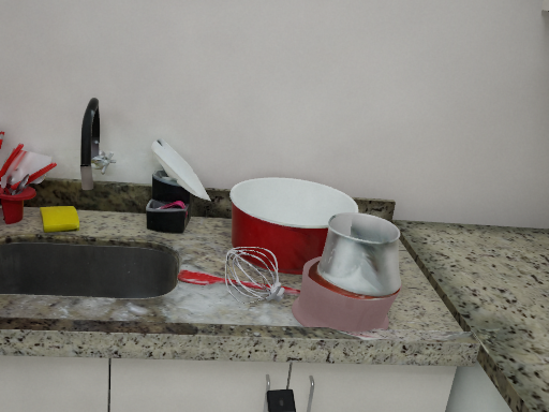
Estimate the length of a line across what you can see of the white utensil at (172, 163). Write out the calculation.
Real size ≈ 19.9 cm
Edge pixels: (152, 143), (208, 200)
Size in the image = √((208 - 152)² + (200 - 143)²) = 80 px
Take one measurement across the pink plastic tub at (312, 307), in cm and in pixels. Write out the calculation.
Real size ≈ 18.1 cm
Edge pixels: (301, 287), (387, 316)
Size in the image = √((387 - 301)² + (316 - 287)²) = 91 px
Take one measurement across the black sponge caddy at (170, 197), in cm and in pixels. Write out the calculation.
Real size ≈ 13.8 cm
Edge pixels: (165, 232), (174, 178)
Size in the image = √((174 - 165)² + (232 - 178)²) = 55 px
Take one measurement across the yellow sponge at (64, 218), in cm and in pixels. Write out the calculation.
Real size ≈ 8.3 cm
Edge pixels: (42, 220), (78, 218)
Size in the image = √((78 - 42)² + (220 - 218)²) = 36 px
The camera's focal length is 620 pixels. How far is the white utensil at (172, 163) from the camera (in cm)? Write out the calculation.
Distance from the camera = focal length × real size / size in the image = 620 × 19.9 / 80 = 154.2 cm
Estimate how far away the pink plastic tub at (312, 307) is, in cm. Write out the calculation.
Distance from the camera = focal length × real size / size in the image = 620 × 18.1 / 91 = 123.3 cm
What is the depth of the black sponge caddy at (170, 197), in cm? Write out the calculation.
Distance from the camera = focal length × real size / size in the image = 620 × 13.8 / 55 = 155.6 cm
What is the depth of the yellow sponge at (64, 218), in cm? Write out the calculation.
Distance from the camera = focal length × real size / size in the image = 620 × 8.3 / 36 = 142.9 cm
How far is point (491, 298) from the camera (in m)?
1.394
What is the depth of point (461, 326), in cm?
130.2
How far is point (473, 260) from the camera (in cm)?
157.6
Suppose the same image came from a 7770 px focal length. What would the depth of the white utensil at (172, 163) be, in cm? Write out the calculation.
Distance from the camera = focal length × real size / size in the image = 7770 × 19.9 / 80 = 1932.8 cm
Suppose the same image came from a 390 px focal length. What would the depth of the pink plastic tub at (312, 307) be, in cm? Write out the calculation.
Distance from the camera = focal length × real size / size in the image = 390 × 18.1 / 91 = 77.6 cm
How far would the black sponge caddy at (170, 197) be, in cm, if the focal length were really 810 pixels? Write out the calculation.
Distance from the camera = focal length × real size / size in the image = 810 × 13.8 / 55 = 203.2 cm
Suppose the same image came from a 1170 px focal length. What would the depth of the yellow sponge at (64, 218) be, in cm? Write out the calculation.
Distance from the camera = focal length × real size / size in the image = 1170 × 8.3 / 36 = 269.8 cm
